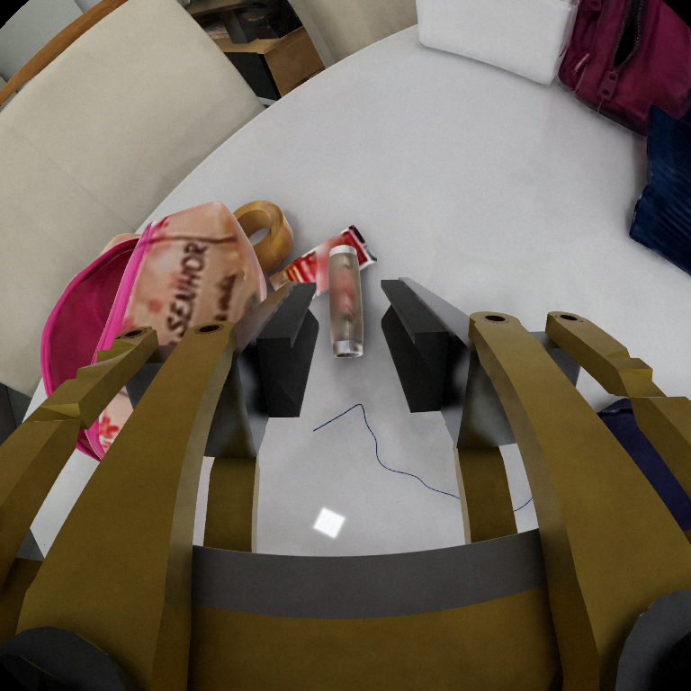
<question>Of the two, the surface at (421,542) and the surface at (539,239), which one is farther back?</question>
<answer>In this photo, of the surface at (421,542) and the surface at (539,239), the more distant one is the surface at (539,239).</answer>
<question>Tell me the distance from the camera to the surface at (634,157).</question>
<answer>In camera coordinates, the surface at (634,157) has a depth of 17.3 cm.</answer>
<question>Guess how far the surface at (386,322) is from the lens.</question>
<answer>From the lens, the surface at (386,322) is about 12.6 cm away.</answer>
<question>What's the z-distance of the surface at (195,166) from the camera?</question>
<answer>The depth of the surface at (195,166) is 29.7 cm.</answer>
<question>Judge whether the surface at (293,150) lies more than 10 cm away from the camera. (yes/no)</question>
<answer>Yes.</answer>
